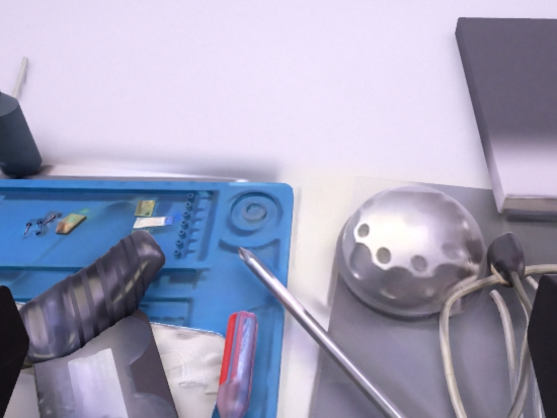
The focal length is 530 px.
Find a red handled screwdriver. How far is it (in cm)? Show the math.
Pixel: (241, 369)
Edges: (221, 362), (252, 367)
Size in the image = √((252 - 221)² + (367 - 362)²) = 31 px
Actual size ≈ 1.5 cm
Distance = focal length · actual size / size in the image = 530 · 1.5 / 31 = 25.6 cm
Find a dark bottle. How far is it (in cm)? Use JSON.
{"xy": [10, 136], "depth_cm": 33.4}
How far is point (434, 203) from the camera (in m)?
0.287
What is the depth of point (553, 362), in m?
0.082
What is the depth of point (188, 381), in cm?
25.8
